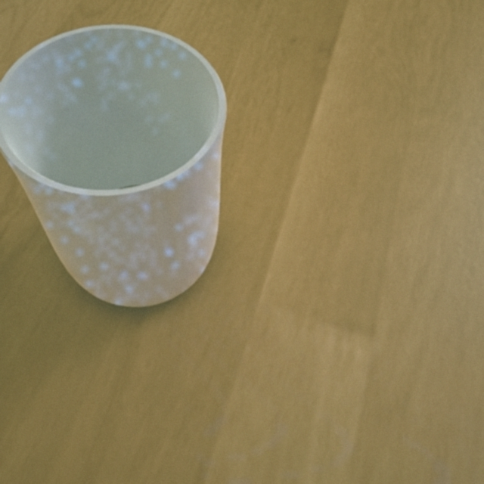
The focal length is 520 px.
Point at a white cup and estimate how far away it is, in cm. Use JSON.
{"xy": [144, 212], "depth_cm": 15.0}
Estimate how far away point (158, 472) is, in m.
0.188
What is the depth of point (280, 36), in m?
0.306
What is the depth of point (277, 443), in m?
0.196
